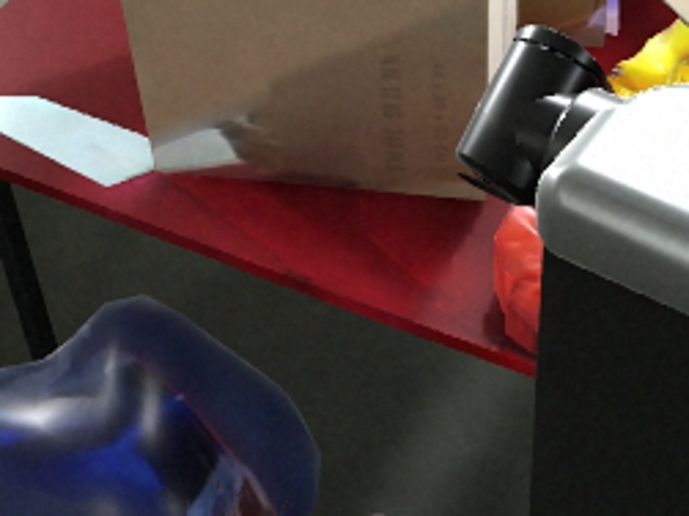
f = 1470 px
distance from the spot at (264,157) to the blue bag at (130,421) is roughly 0.44 meters
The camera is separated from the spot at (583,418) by 1.12 meters.
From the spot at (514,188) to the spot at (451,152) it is 0.72 meters.
